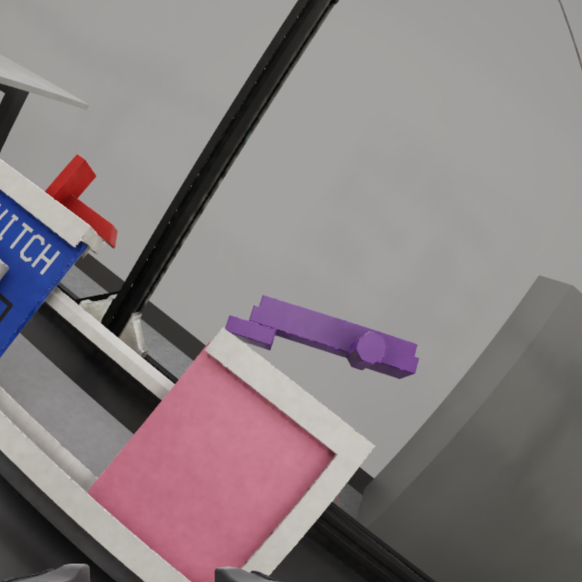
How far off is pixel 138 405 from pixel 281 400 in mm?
208

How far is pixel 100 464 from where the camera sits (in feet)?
0.944

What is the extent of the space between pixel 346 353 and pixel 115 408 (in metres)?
0.214

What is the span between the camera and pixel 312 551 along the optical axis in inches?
14.94

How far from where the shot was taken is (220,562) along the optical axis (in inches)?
8.73

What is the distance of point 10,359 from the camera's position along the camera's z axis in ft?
1.033

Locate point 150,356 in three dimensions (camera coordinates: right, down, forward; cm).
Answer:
(-12.0, 5.6, 43.6)

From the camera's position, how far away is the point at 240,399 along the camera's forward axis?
0.793 feet

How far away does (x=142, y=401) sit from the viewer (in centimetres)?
41.3

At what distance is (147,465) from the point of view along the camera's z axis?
231 millimetres

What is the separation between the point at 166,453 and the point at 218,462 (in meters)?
0.025

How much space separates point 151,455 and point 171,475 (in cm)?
1.3

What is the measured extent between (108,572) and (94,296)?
258 mm

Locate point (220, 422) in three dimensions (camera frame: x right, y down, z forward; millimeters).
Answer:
(-32, 61, 238)

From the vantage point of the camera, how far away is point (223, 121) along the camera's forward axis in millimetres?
382

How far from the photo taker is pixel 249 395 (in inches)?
9.55

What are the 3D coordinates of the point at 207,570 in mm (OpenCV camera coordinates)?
(-34, 130, 220)
